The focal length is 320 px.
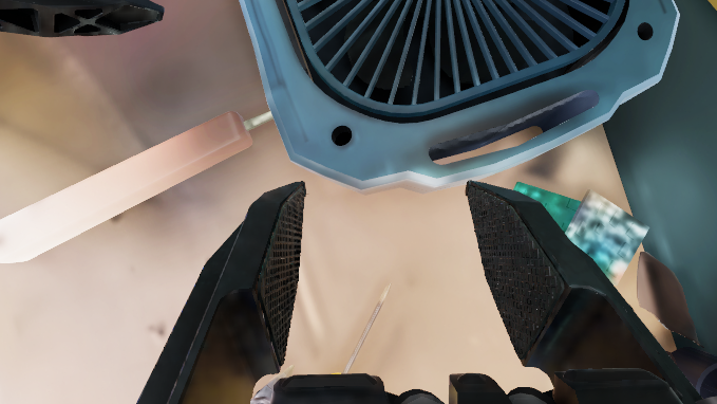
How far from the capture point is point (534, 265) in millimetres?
65

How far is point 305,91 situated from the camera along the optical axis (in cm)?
13.8

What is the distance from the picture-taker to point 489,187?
0.092 metres

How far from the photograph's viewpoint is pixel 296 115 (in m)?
0.138

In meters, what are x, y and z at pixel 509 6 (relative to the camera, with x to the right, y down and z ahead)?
(0.068, -0.088, 0.140)

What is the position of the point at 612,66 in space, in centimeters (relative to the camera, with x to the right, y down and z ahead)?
(11.6, -6.2, 14.0)

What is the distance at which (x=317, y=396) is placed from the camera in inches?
1.05

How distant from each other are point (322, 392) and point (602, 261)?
209mm

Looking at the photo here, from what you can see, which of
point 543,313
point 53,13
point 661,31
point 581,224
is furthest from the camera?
point 581,224

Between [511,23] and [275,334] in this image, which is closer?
[275,334]

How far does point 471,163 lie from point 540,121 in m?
0.075

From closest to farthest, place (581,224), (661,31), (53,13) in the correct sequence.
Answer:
(53,13), (661,31), (581,224)

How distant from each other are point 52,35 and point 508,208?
0.547ft

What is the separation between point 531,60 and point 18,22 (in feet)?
0.643

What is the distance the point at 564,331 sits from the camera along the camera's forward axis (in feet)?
0.205

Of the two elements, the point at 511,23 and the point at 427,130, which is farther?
the point at 511,23

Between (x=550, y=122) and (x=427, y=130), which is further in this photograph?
(x=550, y=122)

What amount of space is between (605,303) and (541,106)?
111mm

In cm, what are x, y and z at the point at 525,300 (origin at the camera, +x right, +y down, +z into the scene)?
(3.7, 2.1, 6.9)

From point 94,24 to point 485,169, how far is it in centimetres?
16.7

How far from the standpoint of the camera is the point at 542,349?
0.222 ft

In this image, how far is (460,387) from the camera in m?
0.028

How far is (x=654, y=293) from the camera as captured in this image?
0.170m
